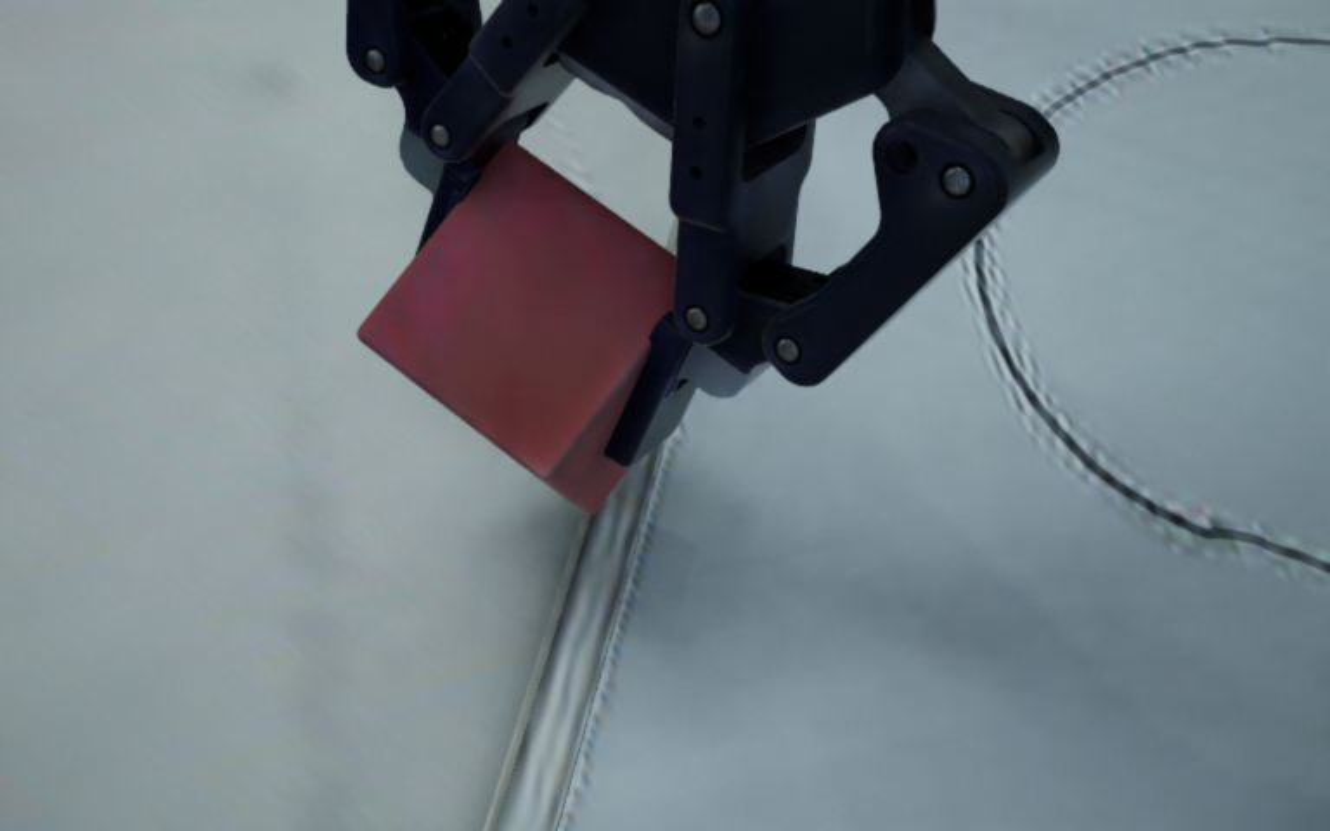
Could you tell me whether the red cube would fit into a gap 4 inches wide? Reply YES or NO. YES
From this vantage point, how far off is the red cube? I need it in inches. 12.3 inches
